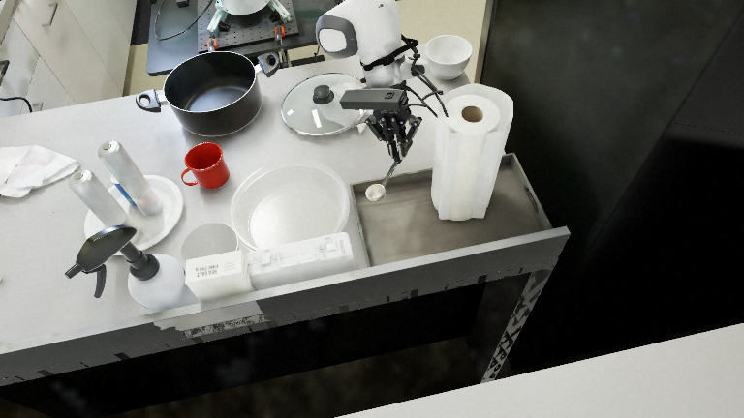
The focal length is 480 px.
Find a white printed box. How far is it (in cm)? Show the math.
Position in the image: (216, 271)
Endpoints: (185, 283), (248, 270)
Span in pixels = √((248 - 185)² + (283 - 270)²) = 64 px
Actual span ≈ 11.2 cm
Depth = focal length × actual span / span in pixels = 480 × 11.2 / 64 = 84.0 cm
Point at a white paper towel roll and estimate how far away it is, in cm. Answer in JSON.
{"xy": [473, 120], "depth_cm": 92.0}
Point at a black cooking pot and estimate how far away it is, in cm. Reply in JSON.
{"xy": [213, 76], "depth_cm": 138.5}
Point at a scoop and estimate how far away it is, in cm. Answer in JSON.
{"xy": [375, 191], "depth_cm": 102.0}
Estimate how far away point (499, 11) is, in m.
1.239
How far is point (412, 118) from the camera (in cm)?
99.4
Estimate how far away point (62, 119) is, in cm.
136.1
